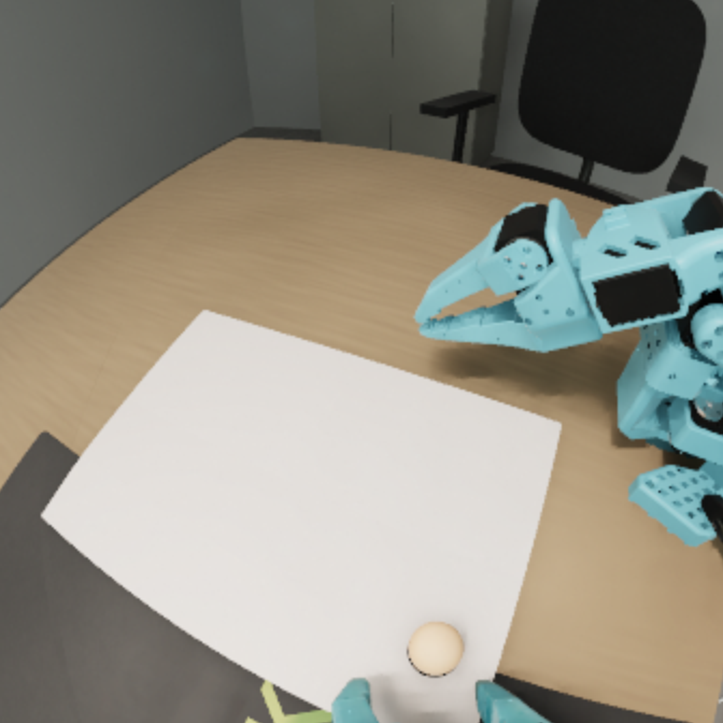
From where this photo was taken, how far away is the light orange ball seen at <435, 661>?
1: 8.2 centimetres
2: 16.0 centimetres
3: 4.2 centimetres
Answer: 2
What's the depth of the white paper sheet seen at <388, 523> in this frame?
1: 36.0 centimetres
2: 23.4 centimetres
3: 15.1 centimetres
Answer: 2
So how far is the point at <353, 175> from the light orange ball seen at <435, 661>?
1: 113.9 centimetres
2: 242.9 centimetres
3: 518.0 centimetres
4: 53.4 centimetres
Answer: 4
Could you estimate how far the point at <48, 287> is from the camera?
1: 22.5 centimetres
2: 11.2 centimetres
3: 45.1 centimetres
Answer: 3
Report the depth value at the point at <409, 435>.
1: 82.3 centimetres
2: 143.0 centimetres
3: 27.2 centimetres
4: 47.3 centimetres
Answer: 3
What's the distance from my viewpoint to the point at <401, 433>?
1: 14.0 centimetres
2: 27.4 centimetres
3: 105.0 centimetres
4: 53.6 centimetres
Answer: 2
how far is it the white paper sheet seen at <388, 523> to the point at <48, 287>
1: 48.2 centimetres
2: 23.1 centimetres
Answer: 1
